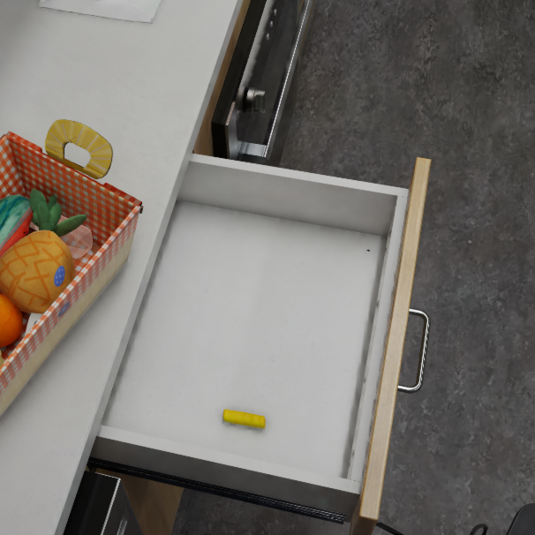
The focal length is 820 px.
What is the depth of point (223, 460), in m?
0.853
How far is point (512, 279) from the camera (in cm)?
187.5
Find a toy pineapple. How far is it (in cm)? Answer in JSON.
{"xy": [45, 261], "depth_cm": 80.4}
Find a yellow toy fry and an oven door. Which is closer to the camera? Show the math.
Yellow toy fry: at (241, 418), depth ≈ 96.2 cm
Oven door: at (262, 131), depth ≈ 151.5 cm
Comparison: 96.2 < 151.5
Answer: yellow toy fry
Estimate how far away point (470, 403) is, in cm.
172.6
